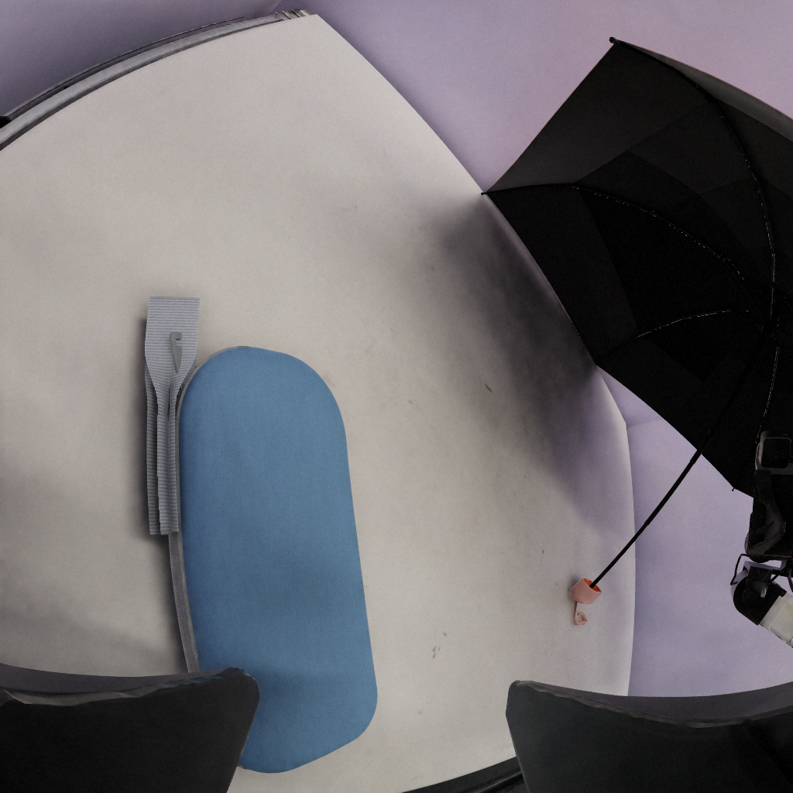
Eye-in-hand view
the point at (7,204) sideways correction (cm) ... left: 17
fingertip distance (the point at (335,215)) (cm) ... 28
fingertip move to the point at (22,324) (L/R, U/D, F/B) (cm) ... left: 15, then up: 9, then forward: 5
forward gap from the gripper tips along the gripper's axis to the point at (7,204) (cm) ... 5
